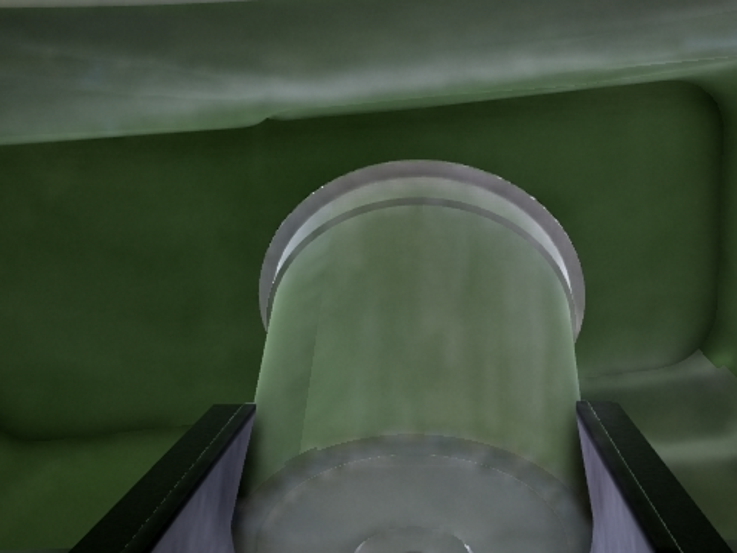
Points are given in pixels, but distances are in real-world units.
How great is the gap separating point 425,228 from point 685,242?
0.387 feet

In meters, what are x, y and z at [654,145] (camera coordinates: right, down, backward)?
(0.072, -0.033, -0.168)

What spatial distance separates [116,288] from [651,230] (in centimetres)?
13.7

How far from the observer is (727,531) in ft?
0.417

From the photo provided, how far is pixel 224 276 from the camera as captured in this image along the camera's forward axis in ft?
0.589

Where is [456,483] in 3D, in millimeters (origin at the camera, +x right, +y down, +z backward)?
(8, 19, -63)

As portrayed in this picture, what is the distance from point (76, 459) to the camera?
18.4cm

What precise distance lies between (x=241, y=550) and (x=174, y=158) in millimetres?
120

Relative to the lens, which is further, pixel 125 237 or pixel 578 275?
pixel 125 237

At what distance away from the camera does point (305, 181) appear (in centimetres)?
17.2

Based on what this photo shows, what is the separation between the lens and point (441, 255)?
0.081 m

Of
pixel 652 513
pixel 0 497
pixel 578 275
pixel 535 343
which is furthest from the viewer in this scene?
pixel 0 497

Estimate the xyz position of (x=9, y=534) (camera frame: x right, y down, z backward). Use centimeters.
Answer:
(-7.7, 5.6, -15.9)

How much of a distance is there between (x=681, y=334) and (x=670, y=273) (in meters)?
0.018

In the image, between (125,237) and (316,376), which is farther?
(125,237)

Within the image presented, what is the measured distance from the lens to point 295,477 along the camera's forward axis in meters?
0.064

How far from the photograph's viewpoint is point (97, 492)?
6.67 inches

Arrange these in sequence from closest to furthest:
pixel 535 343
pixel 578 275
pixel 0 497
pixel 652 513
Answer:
pixel 652 513, pixel 535 343, pixel 578 275, pixel 0 497

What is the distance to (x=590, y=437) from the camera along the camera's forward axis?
6.7cm

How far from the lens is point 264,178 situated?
0.565 ft

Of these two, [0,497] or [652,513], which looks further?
[0,497]

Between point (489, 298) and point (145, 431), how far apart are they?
0.462 feet
